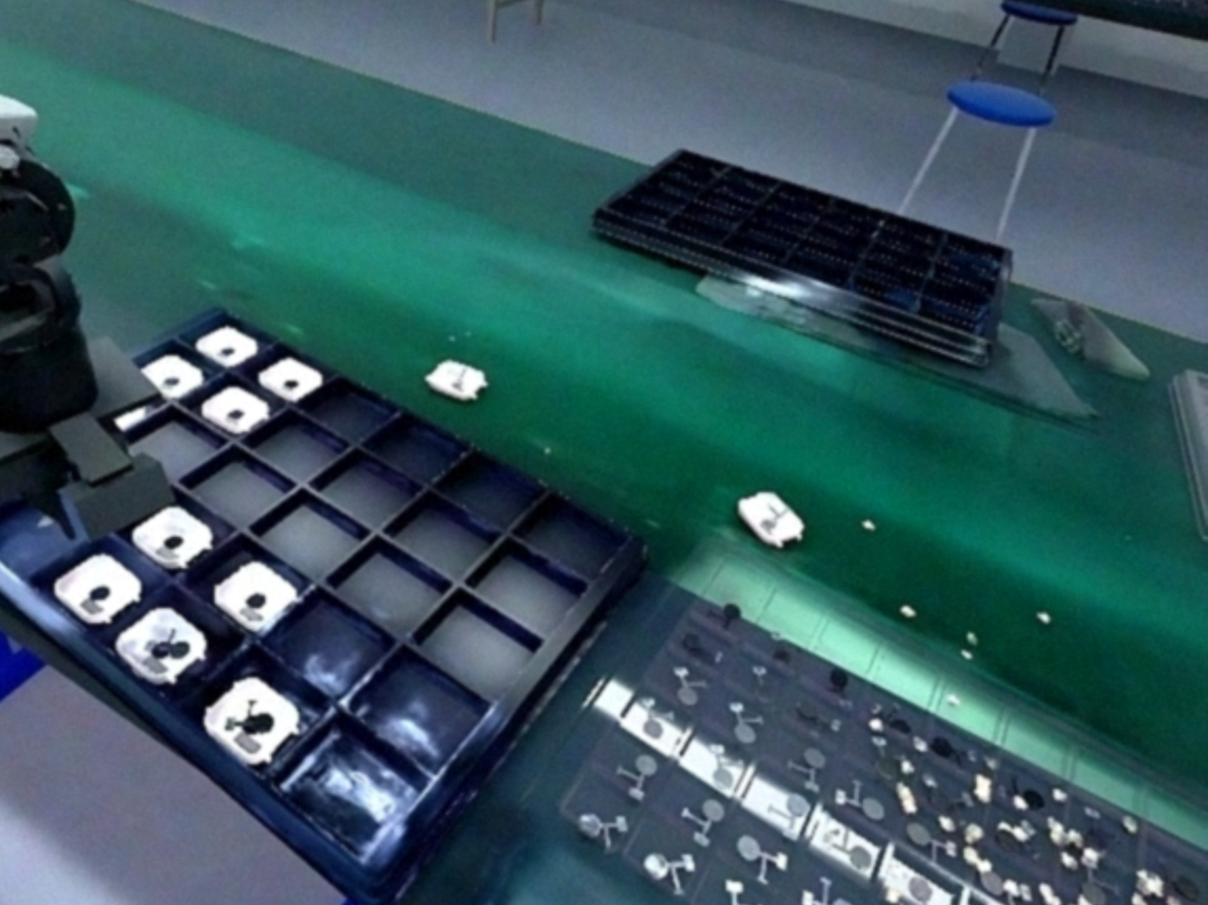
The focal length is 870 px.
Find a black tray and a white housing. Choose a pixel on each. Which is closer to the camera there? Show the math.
Black tray: pixel (365, 792), depth ≈ 48.6 cm
White housing: pixel (255, 581), depth ≈ 59.0 cm
Depths: 48.6 < 59.0
Closer to the camera: black tray
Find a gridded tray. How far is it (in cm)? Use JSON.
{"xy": [990, 710], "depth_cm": 58.4}
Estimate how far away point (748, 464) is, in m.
0.770
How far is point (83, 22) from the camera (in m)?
1.521
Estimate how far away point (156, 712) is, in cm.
50.6
